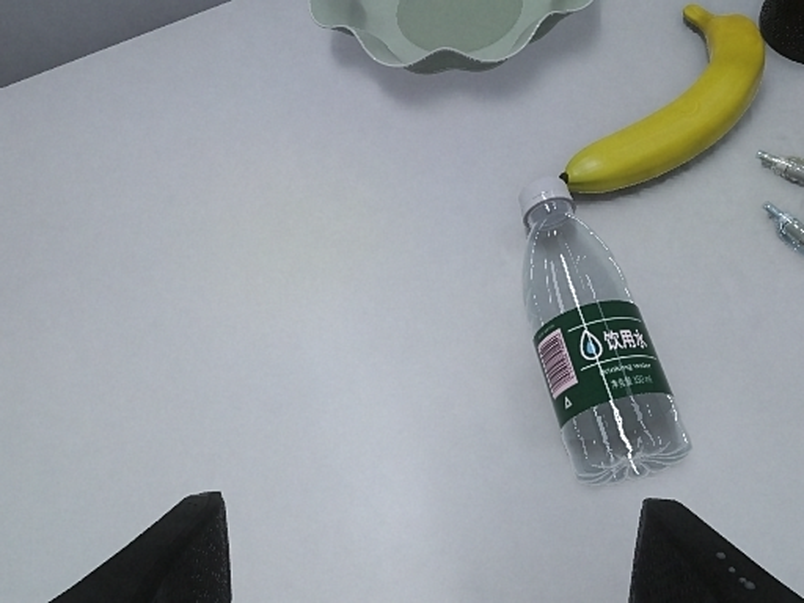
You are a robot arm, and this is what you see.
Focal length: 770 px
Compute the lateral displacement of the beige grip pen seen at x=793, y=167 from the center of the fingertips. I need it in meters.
Right 0.23 metres
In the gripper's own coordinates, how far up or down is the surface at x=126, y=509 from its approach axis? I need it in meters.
Down 0.18 metres
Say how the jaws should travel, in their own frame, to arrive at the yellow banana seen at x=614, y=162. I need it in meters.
Right 0.12 metres, up 0.01 metres, forward 0.37 metres
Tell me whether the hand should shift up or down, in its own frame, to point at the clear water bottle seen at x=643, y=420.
Down
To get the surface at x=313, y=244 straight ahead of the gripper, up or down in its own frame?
Down
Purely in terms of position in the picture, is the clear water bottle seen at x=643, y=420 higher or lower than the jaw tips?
Higher
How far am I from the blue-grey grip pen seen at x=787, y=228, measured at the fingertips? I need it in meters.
About 0.41 metres
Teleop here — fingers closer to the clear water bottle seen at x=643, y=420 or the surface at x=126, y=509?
The clear water bottle seen at x=643, y=420
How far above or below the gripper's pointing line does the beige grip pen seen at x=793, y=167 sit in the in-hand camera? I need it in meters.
Up 0.01 metres
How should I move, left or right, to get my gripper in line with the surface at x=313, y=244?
Left
